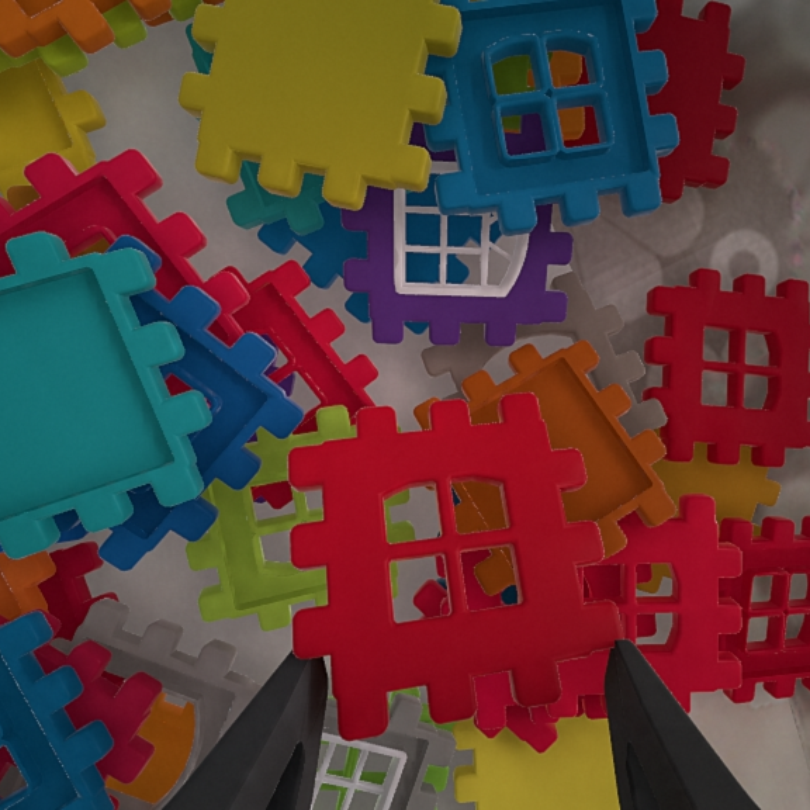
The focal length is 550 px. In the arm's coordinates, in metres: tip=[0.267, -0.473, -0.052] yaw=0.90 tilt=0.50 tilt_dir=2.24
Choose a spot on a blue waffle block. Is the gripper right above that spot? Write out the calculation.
Blue waffle block: pixel (483, 144)
Spot straight below the gripper: (447, 572)
Error right in the image ≈ 0.007 m
Error up in the image ≈ 0.101 m
Image right, in the arm's axes = (cos(yaw), sin(yaw)) = (cos(0.90), sin(0.90)) = (0.622, 0.783)
Image up, in the arm's axes = (-sin(yaw), cos(yaw)) = (-0.783, 0.622)
Move = error right × image right + error up × image up = 0.007 × (0.622, 0.783) + 0.101 × (-0.783, 0.622) = (-0.075, 0.068) m
Target = tip + move = (0.267, -0.473) + (-0.075, 0.068) = (0.192, -0.405) m
Length of the move = √((-0.075)² + 0.068²) = 0.101 m
Lined up (within 0.02 m)? 0.101 ≥ 0.02, so no
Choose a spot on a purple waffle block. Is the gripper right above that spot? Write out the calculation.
Purple waffle block: pixel (525, 281)
Spot straight below the gripper: (447, 572)
Error right in the image ≈ 0.019 m
Error up in the image ≈ 0.074 m
Image right, in the arm's axes = (cos(yaw), sin(yaw)) = (cos(0.90), sin(0.90)) = (0.622, 0.783)
Image up, in the arm's axes = (-sin(yaw), cos(yaw)) = (-0.783, 0.622)
Move = error right × image right + error up × image up = 0.019 × (0.622, 0.783) + 0.074 × (-0.783, 0.622) = (-0.046, 0.061) m
Target = tip + move = (0.267, -0.473) + (-0.046, 0.061) = (0.221, -0.412) m
Length of the move = √((-0.046)² + 0.061²) = 0.076 m
Lined up (within 0.02 m)? 0.076 ≥ 0.02, so no
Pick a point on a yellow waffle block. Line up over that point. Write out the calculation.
Yellow waffle block: pixel (350, 78)
Spot straight below the gripper: (447, 572)
Error right in the image ≈ -0.021 m
Error up in the image ≈ 0.112 m
Image right, in the arm's axes = (cos(yaw), sin(yaw)) = (cos(0.90), sin(0.90)) = (0.622, 0.783)
Image up, in the arm's axes = (-sin(yaw), cos(yaw)) = (-0.783, 0.622)
Move = error right × image right + error up × image up = -0.021 × (0.622, 0.783) + 0.112 × (-0.783, 0.622) = (-0.101, 0.053) m
Target = tip + move = (0.267, -0.473) + (-0.101, 0.053) = (0.166, -0.420) m
Length of the move = √((-0.101)² + 0.053²) = 0.114 m
Lined up to begin with (within 0.02 m)? 0.114 ≥ 0.02, so no
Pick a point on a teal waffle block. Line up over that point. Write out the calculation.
Teal waffle block: pixel (26, 342)
Spot straight below the gripper: (447, 572)
Error right in the image ≈ -0.081 m
Error up in the image ≈ 0.057 m
Image right, in the arm's axes = (cos(yaw), sin(yaw)) = (cos(0.90), sin(0.90)) = (0.622, 0.783)
Image up, in the arm's axes = (-sin(yaw), cos(yaw)) = (-0.783, 0.622)
Move = error right × image right + error up × image up = -0.081 × (0.622, 0.783) + 0.057 × (-0.783, 0.622) = (-0.095, -0.028) m
Target = tip + move = (0.267, -0.473) + (-0.095, -0.028) = (0.172, -0.501) m
Length of the move = √((-0.095)² + (-0.028)²) = 0.099 m
Lined up to begin with (within 0.02 m)? 0.099 ≥ 0.02, so no
